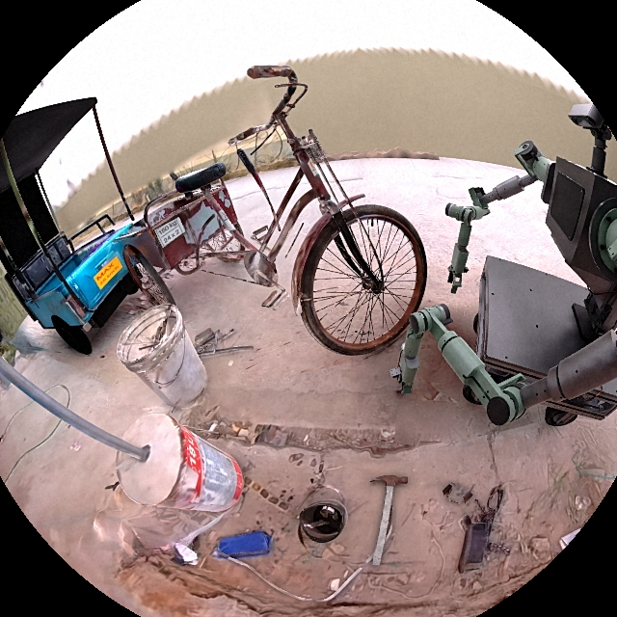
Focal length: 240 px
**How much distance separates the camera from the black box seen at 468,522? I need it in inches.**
Around 16.1 inches.

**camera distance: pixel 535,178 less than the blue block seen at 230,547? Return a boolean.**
False

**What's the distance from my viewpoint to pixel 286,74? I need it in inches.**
Around 13.9 inches.

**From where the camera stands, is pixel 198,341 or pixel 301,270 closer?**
Pixel 301,270.

